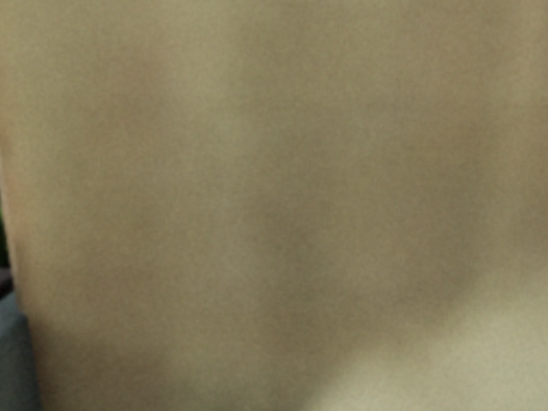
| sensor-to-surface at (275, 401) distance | 6.2 cm |
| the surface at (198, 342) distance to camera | 6.1 cm |
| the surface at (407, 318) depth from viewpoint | 5.9 cm |
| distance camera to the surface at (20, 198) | 6.0 cm |
